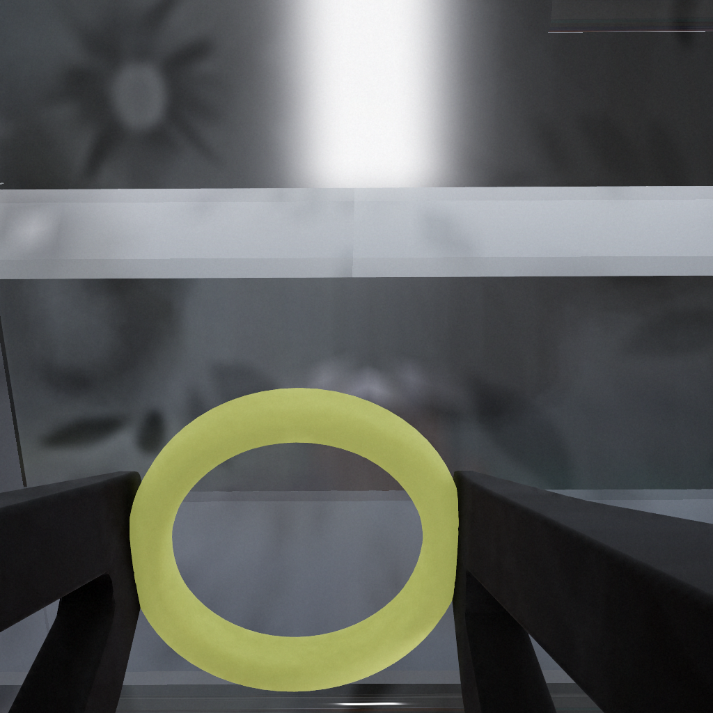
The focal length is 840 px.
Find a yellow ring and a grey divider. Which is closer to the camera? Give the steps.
Yellow ring: at (186, 459), depth ~ 9.3 cm
Grey divider: at (358, 216), depth ~ 13.4 cm
Comparison: 9.3 < 13.4
Closer: yellow ring
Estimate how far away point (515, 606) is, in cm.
6.8
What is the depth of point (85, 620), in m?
0.090
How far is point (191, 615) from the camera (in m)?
0.106
